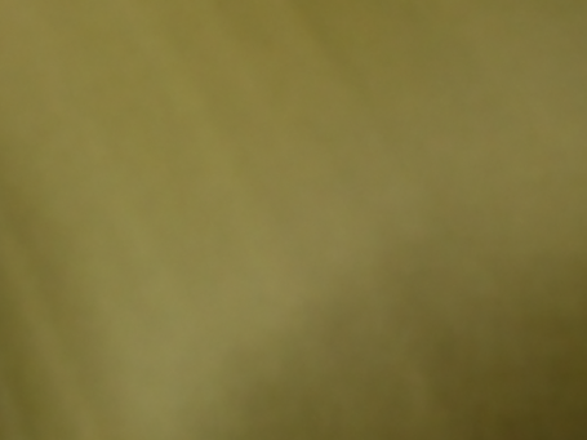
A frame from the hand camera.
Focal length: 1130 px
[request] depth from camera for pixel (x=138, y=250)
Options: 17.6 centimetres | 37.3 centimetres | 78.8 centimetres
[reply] 17.6 centimetres
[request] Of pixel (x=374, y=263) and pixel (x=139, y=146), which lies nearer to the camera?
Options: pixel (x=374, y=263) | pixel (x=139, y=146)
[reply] pixel (x=374, y=263)
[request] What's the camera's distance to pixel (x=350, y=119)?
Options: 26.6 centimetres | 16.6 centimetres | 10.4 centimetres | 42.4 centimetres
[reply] 16.6 centimetres
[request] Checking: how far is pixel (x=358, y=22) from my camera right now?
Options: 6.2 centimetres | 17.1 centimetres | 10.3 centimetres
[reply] 17.1 centimetres
